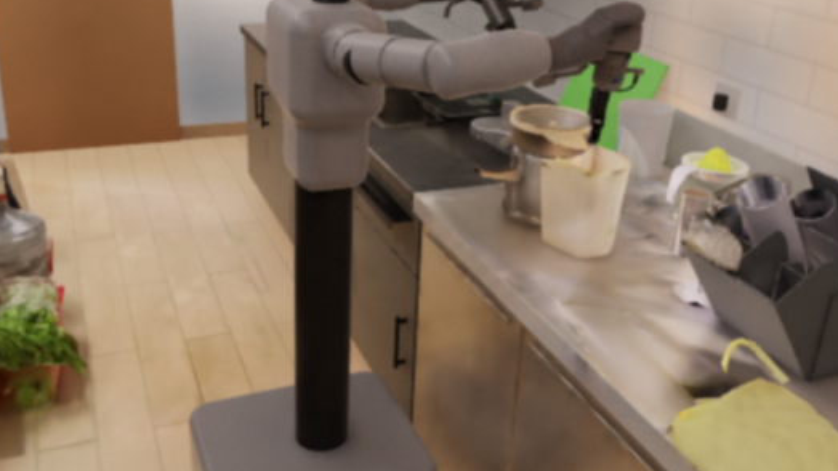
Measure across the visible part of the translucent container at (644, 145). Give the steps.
Actual span ≈ 23.1 cm
Edges: (642, 179), (647, 99)
Apparent span = √((647 − 642)² + (179 − 99)²) = 80 px
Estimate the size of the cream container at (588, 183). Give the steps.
Actual span ≈ 23.8 cm
Edges: (585, 152), (585, 257)
Apparent span = 257 − 152 = 105 px
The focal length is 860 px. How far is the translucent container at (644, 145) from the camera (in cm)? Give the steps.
Distance = focal length × actual span / apparent span = 860 × 23.1 / 80 = 248.3 cm
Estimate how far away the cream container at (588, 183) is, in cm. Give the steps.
Distance = focal length × actual span / apparent span = 860 × 23.8 / 105 = 194.9 cm
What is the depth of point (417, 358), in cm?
229.8
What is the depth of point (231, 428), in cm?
212.7
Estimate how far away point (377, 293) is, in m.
2.551
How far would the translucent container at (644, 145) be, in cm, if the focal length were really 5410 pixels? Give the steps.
Distance = focal length × actual span / apparent span = 5410 × 23.1 / 80 = 1562.1 cm
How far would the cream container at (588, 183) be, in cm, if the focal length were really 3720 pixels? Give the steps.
Distance = focal length × actual span / apparent span = 3720 × 23.8 / 105 = 843.2 cm
